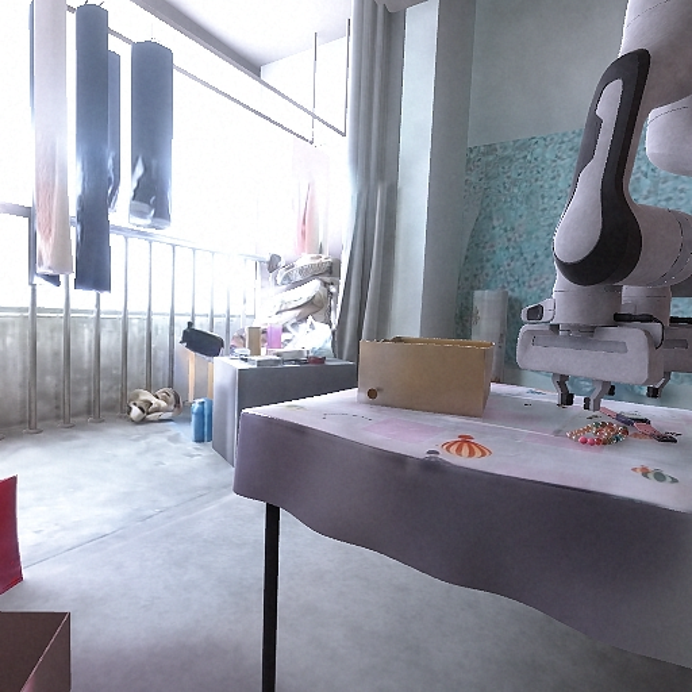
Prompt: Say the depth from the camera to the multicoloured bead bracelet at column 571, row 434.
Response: 62.4cm

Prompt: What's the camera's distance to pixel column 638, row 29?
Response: 50.0cm

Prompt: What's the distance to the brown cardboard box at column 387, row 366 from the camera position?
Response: 81.0cm

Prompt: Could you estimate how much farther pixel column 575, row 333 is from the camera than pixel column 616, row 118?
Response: 13.3cm

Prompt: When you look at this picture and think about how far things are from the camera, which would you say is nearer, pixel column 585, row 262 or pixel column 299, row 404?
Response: Pixel column 585, row 262

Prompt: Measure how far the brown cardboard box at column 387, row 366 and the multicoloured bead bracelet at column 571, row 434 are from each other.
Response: 32.0cm

